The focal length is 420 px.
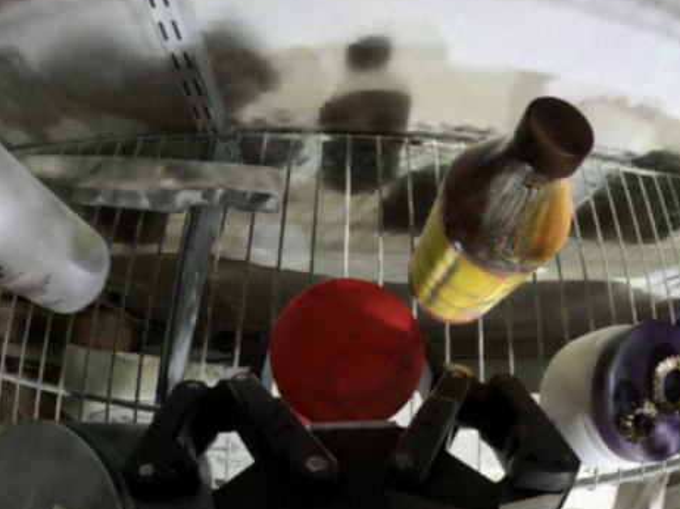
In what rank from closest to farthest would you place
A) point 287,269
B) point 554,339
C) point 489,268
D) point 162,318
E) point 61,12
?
point 489,268 < point 61,12 < point 287,269 < point 162,318 < point 554,339

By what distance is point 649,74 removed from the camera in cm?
27.4

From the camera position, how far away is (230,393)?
15.1 cm

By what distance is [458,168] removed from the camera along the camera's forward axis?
0.19 m

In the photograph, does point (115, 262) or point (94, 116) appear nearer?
point (94, 116)

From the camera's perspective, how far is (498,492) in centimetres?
10.2

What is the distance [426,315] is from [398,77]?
836 mm

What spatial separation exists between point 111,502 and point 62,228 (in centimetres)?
19.1

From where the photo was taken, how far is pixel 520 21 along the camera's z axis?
0.26 m

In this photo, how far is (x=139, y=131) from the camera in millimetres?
395

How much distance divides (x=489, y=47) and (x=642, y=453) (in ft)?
0.99

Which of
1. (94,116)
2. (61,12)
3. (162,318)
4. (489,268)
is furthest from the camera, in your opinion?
(162,318)

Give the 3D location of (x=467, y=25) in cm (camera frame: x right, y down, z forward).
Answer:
(9.6, -17.0, 26.8)

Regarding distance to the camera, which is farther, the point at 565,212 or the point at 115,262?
the point at 115,262

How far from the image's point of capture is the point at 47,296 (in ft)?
0.83

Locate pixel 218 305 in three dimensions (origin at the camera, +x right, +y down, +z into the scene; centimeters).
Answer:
(-32.5, 13.6, 107.7)

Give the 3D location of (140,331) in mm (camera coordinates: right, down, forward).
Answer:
(-732, 284, 1391)

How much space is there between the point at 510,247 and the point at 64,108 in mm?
428

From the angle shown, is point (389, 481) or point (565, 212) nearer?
point (389, 481)

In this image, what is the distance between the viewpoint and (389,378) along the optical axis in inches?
6.21

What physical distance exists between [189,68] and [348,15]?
0.428ft

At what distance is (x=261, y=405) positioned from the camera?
13.1cm

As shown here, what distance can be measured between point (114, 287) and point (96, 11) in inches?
34.83
